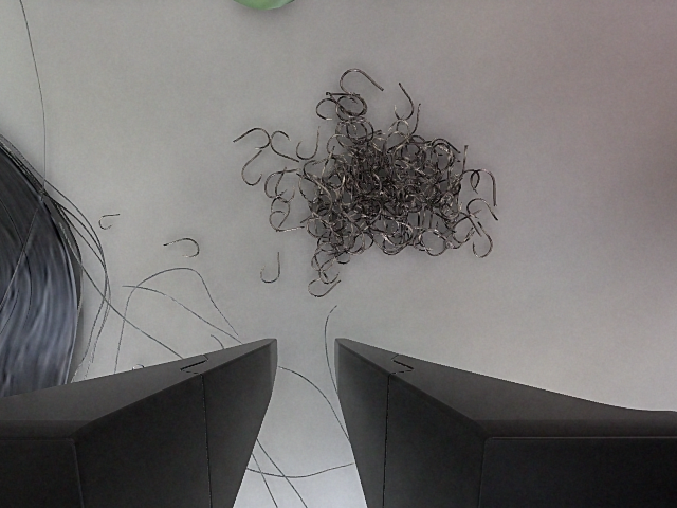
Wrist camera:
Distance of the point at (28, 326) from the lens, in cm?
10.0 centimetres
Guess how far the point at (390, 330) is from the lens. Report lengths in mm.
133 millimetres
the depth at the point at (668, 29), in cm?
13.2 centimetres
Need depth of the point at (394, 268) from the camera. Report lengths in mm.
129 millimetres
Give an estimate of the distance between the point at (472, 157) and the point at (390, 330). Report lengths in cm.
9.3 centimetres
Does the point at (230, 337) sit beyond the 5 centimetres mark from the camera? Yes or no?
yes
